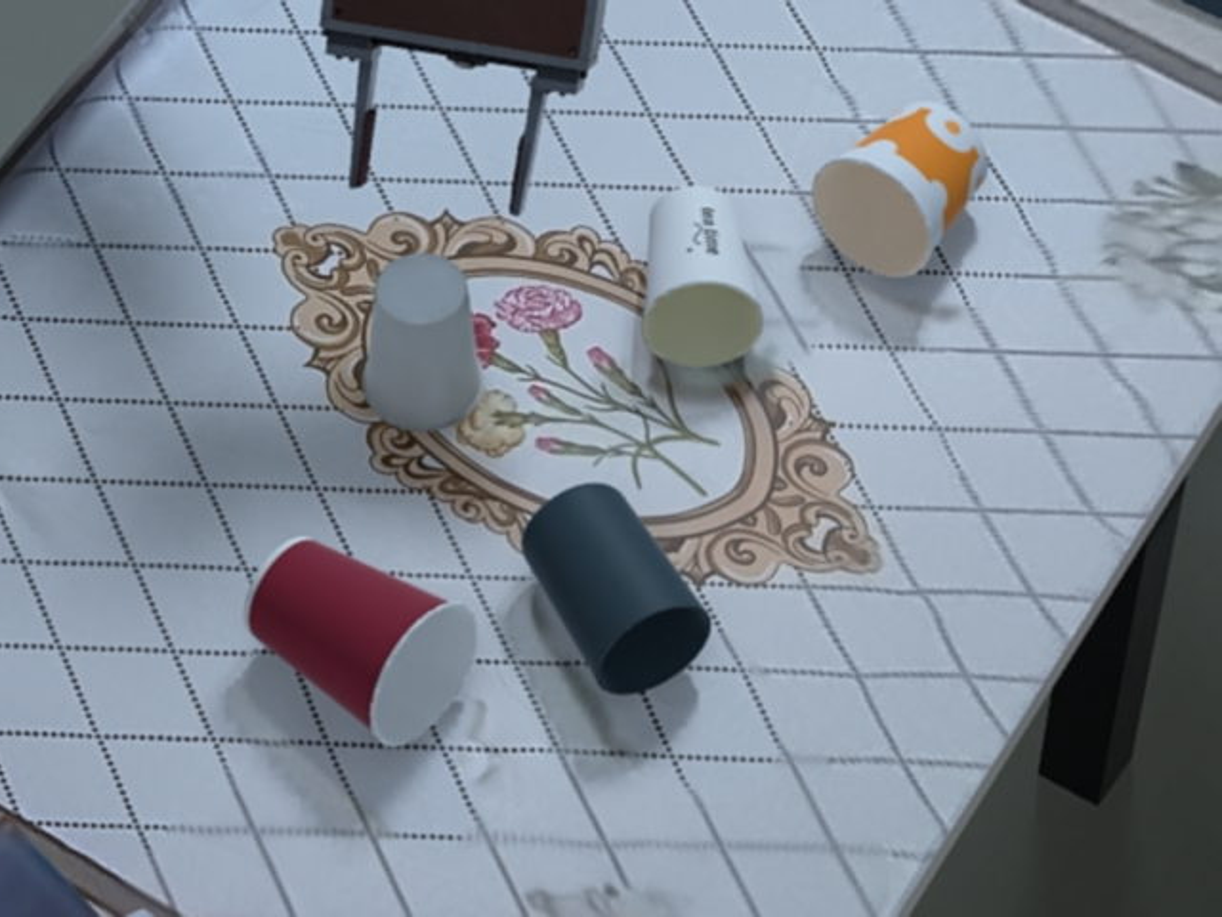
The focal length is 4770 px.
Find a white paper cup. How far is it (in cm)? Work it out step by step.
Pixel: (409, 362)
Edges: (423, 252), (423, 431)
Size in the image = 431 − 252 = 179 px
Real size ≈ 10.6 cm
Distance from the camera = focal length × real size / size in the image = 4770 × 10.6 / 179 = 282.5 cm
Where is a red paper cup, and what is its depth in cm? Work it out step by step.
Pixel: (294, 600)
Edges: (275, 550), (454, 699)
Size in the image = √((454 − 275)² + (699 − 550)²) = 233 px
Real size ≈ 12.9 cm
Distance from the camera = focal length × real size / size in the image = 4770 × 12.9 / 233 = 264.1 cm
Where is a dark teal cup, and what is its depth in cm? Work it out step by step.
Pixel: (573, 562)
Edges: (559, 492), (670, 678)
Size in the image = √((670 − 559)² + (678 − 492)²) = 217 px
Real size ≈ 12.0 cm
Distance from the camera = focal length × real size / size in the image = 4770 × 12.0 / 217 = 263.8 cm
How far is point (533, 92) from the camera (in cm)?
264.1
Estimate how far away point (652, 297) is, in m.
2.74
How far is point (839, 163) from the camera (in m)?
2.77
